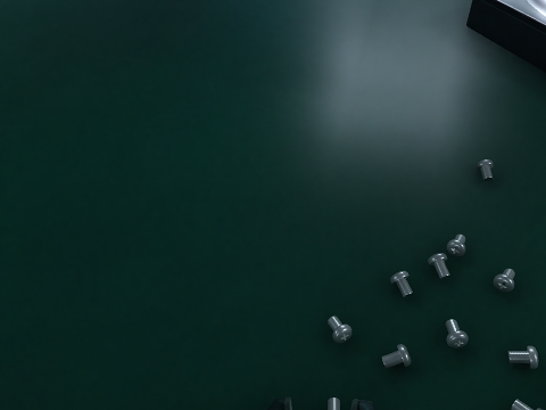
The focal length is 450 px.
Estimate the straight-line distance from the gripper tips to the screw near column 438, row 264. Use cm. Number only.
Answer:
5.8
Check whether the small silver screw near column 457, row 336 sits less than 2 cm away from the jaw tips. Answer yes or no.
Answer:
No.
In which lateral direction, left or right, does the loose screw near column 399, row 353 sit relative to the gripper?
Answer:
right
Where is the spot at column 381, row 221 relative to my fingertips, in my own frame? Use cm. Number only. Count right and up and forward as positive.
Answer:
[1.9, 2.0, 6.3]
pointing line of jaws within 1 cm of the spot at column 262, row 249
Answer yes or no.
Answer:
No.
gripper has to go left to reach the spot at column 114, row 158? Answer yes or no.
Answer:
Yes.
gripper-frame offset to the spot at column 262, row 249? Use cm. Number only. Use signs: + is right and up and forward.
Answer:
[-1.8, 1.4, 5.5]
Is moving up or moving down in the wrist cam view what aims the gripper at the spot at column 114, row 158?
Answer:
up
